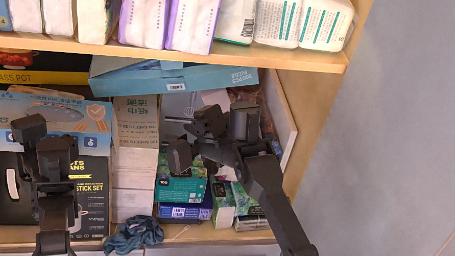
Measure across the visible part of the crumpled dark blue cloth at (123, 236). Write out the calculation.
Real size: about 16.3 cm
Edges: (102, 245), (159, 224)
Size in the image = sqrt((159 - 102)^2 + (245 - 224)^2) = 61 px
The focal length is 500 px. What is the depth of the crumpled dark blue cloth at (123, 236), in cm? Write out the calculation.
Distance = focal length * real size / size in the image = 500 * 16.3 / 61 = 133.6 cm
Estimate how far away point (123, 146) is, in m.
1.23
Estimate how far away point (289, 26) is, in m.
1.04
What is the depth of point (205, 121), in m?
0.94
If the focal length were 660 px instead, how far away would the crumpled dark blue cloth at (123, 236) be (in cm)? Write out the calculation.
Distance = focal length * real size / size in the image = 660 * 16.3 / 61 = 176.4 cm
